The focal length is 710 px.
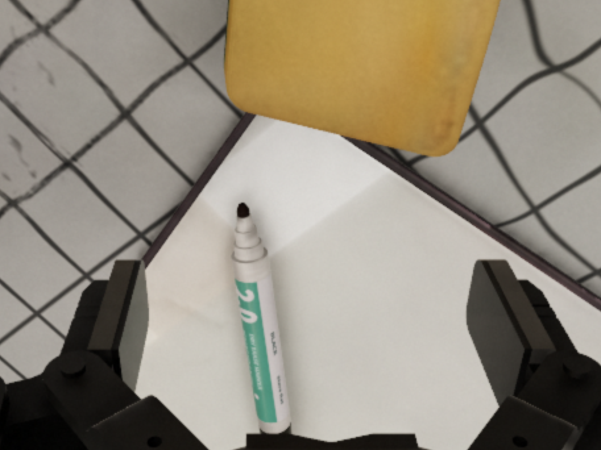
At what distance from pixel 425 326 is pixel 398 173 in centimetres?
8.3

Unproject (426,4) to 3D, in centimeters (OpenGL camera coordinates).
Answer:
(3.7, 6.4, -20.7)

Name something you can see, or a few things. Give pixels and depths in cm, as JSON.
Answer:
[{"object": "marker", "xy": [266, 382], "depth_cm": 34.0}]

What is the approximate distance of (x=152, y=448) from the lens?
4.59 inches

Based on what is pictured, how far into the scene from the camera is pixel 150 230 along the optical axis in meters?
0.330

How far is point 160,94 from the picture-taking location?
0.977 feet

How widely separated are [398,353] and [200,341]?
0.320 feet

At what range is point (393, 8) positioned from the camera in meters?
0.209

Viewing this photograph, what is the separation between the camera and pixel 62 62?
0.292 m

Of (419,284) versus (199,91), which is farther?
(419,284)

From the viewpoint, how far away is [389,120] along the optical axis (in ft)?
0.739

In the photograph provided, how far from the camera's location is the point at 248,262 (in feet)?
1.014

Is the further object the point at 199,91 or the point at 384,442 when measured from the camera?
the point at 199,91

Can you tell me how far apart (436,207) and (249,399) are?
142 millimetres

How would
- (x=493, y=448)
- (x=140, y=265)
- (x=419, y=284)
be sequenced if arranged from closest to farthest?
(x=493, y=448) → (x=140, y=265) → (x=419, y=284)

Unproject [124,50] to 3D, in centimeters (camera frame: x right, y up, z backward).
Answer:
(-7.3, 7.3, -28.8)

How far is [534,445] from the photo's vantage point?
0.121 m

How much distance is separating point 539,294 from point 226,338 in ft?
0.663
